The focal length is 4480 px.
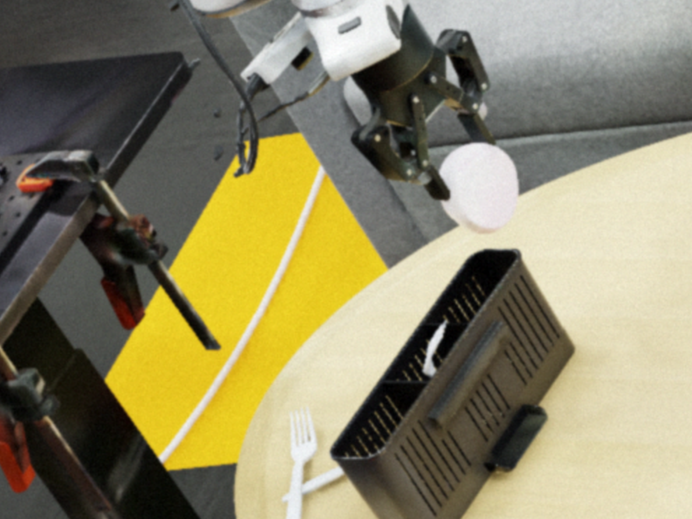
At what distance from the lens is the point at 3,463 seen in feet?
13.528

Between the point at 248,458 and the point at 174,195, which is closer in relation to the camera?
the point at 248,458

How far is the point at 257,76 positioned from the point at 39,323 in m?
0.518

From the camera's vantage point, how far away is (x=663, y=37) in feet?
14.845

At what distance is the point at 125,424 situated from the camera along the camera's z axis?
4.271 m

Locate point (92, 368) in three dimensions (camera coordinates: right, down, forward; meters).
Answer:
(-0.239, 0.103, 4.241)

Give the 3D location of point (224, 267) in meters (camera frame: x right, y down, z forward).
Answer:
(-0.148, 0.010, 5.458)

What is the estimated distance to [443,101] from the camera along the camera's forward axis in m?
3.799

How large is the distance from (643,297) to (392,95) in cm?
33.7

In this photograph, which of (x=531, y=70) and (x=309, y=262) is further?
(x=309, y=262)

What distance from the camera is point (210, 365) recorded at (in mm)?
5301

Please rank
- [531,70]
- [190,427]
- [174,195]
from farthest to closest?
[174,195] → [190,427] → [531,70]

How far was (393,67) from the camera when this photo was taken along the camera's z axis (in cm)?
373.4

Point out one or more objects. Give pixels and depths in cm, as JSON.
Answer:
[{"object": "black container", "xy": [464, 381], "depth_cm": 381.4}, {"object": "white fork", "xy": [292, 515], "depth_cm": 393.7}]

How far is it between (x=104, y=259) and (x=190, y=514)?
0.949 feet

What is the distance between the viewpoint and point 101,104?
4264mm

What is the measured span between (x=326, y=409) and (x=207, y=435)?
1143 millimetres

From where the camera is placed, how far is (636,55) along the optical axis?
453.8 cm
